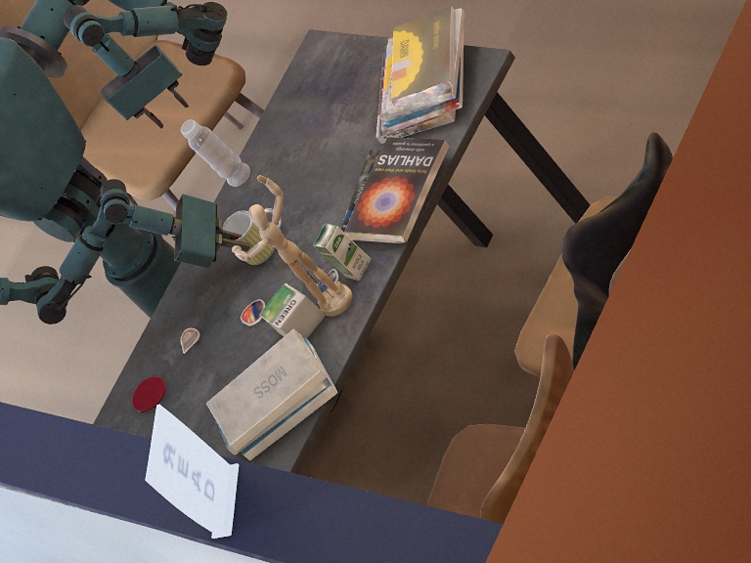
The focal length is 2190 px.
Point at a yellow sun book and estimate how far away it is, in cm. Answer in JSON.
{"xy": [422, 56], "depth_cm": 454.5}
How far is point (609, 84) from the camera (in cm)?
545.8
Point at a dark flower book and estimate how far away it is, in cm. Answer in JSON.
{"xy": [382, 210], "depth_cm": 445.2}
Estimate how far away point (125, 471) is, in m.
3.875
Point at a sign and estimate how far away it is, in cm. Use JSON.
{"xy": [171, 462], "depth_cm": 357.9}
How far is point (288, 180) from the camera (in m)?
4.736
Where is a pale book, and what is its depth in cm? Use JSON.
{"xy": [286, 379], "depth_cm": 429.5}
